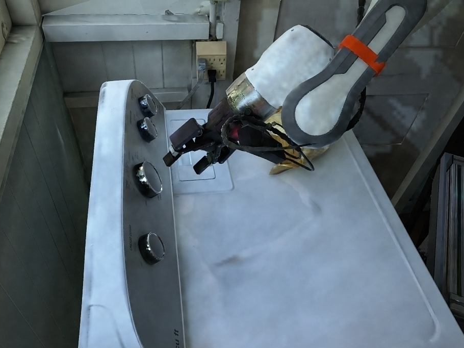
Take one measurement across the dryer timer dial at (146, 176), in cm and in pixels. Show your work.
Real span ≈ 6.8 cm
Edge pixels: (140, 163), (156, 195)
Span in the image = √((156 - 140)² + (195 - 163)²) = 36 px
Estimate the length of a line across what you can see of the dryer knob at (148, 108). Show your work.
Real span ≈ 5.0 cm
Edge pixels: (142, 96), (152, 116)
Span in the image = √((152 - 142)² + (116 - 96)²) = 22 px
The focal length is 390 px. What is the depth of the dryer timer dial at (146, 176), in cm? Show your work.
Depth = focal length · real span / span in the image = 390 · 6.8 / 36 = 73.7 cm
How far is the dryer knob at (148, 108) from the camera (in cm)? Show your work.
Depth = focal length · real span / span in the image = 390 · 5.0 / 22 = 88.6 cm
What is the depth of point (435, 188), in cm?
116.9
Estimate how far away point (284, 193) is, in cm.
91.4
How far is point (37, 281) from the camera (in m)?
0.842
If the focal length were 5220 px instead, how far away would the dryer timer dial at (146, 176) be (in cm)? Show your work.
Depth = focal length · real span / span in the image = 5220 · 6.8 / 36 = 986.0 cm
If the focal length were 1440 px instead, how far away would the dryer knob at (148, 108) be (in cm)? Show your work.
Depth = focal length · real span / span in the image = 1440 · 5.0 / 22 = 327.3 cm
